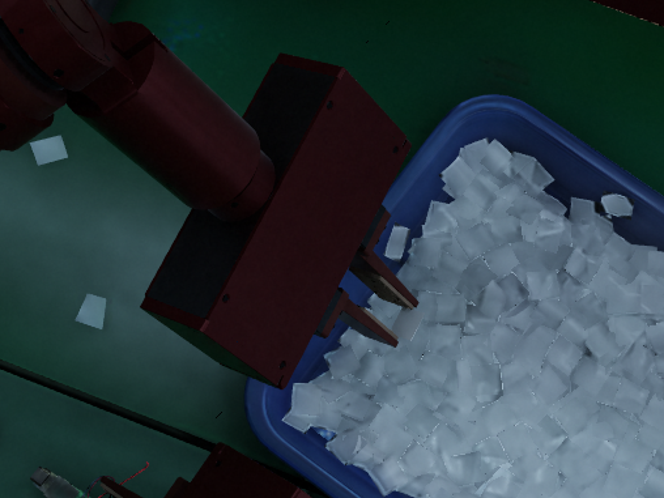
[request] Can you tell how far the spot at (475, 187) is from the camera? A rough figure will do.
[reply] About 91 centimeters
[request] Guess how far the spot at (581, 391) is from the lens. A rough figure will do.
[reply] About 89 centimeters
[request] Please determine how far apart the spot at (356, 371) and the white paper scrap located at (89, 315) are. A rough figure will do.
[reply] About 16 centimeters
